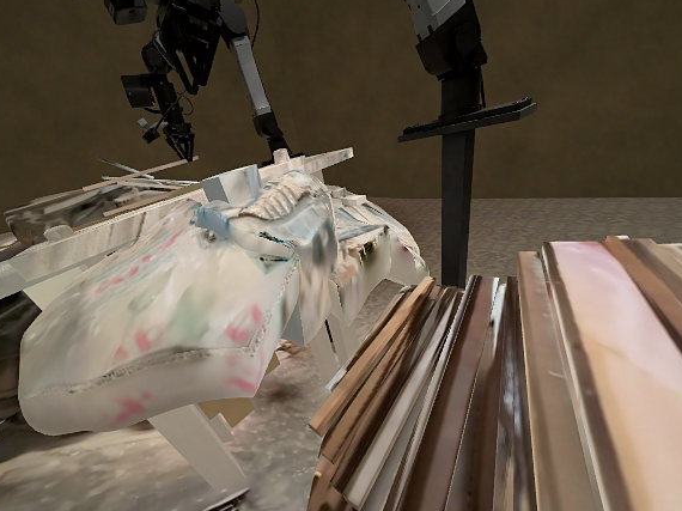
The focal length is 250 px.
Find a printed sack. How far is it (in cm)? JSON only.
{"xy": [134, 367], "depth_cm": 21.3}
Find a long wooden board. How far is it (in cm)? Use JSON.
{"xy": [77, 245], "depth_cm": 29.1}
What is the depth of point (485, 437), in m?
0.21
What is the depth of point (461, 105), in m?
0.44
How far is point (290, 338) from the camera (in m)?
0.32
